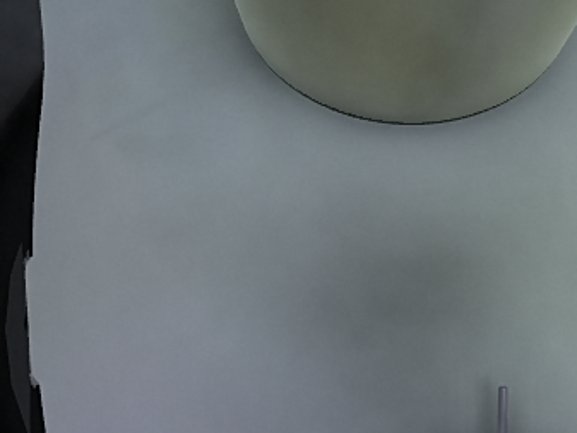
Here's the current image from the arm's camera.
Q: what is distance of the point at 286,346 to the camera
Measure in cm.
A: 20.3
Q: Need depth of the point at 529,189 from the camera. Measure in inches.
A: 7.6
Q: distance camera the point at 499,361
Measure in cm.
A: 18.6
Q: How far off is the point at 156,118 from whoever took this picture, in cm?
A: 22.9
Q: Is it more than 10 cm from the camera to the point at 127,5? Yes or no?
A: yes
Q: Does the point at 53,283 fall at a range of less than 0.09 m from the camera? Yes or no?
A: no
